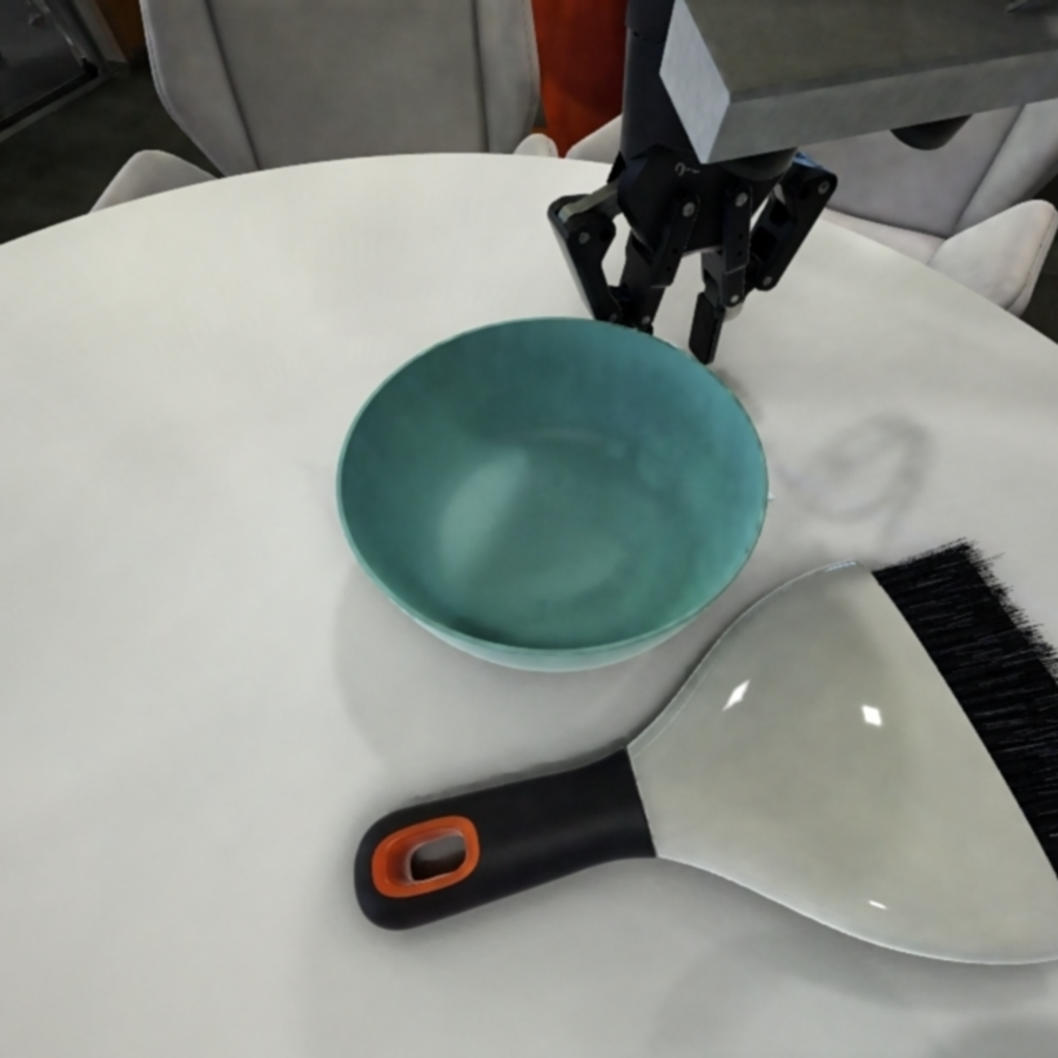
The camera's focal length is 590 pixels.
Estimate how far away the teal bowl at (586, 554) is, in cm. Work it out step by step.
True size ≈ 16.9 cm
Opposite edges: (417, 622), (687, 352)
Apparent size = √((687 − 417)² + (622 − 352)²) = 382 px
Distance = focal length × true size / apparent size = 590 × 16.9 / 382 = 26.1 cm
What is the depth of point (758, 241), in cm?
31.7
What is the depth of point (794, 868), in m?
0.188
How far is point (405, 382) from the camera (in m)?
0.270
